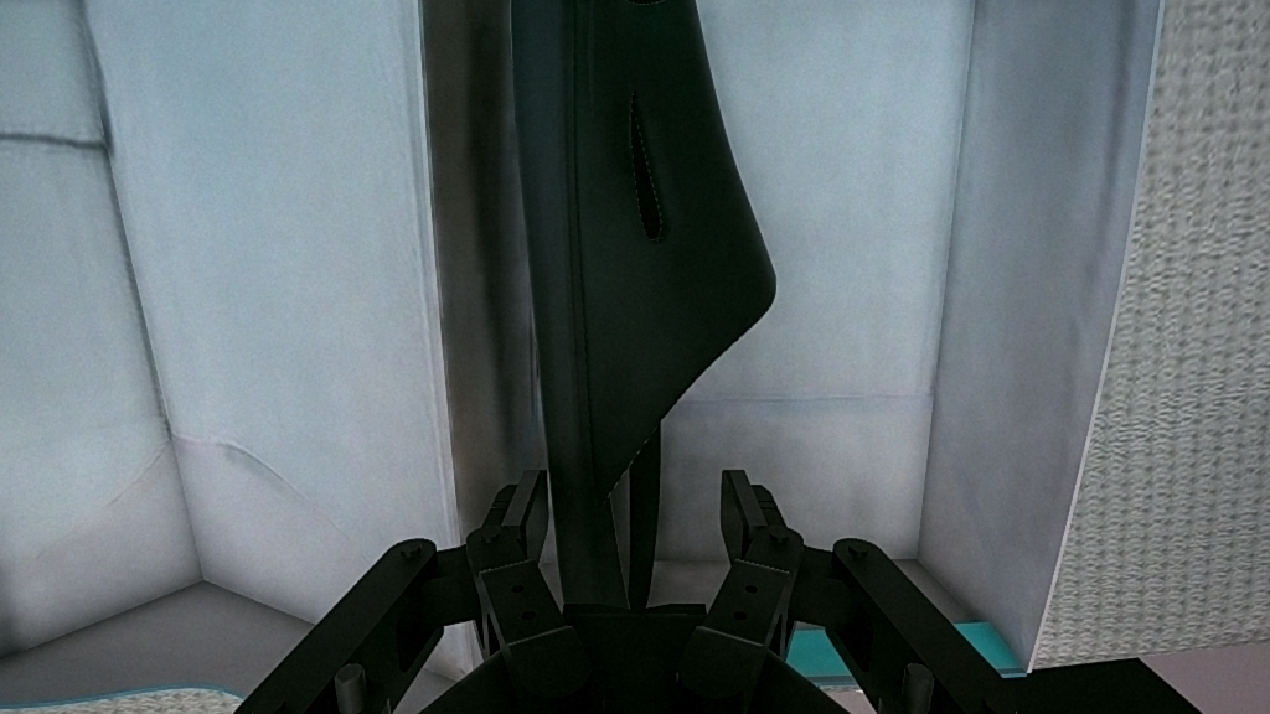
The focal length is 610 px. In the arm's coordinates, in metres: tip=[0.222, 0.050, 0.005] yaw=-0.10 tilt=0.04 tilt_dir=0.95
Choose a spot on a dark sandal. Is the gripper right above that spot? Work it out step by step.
Dark sandal: at (593, 158)
Going straight down, the gripper lands at: (630, 408)
Offset right in the picture ≈ -0.013 m
Offset up in the picture ≈ 0.106 m
Picture right, in the arm's axes = (cos(yaw), sin(yaw)) = (cos(-0.10), sin(-0.10)) = (0.995, -0.100)
Picture up, in the arm's axes = (-sin(yaw), cos(yaw)) = (0.100, 0.995)
Move = offset right × picture right + offset up × picture up = -0.013 × (0.995, -0.100) + 0.106 × (0.100, 0.995) = (-0.002, 0.107) m
Goal = tip + move = (0.222, 0.050) + (-0.002, 0.107) = (0.220, 0.157) m
Length of the move = √((-0.002)² + 0.107²) = 0.107 m
Lined up (within 0.02 m)? 0.107 ≥ 0.02, so no
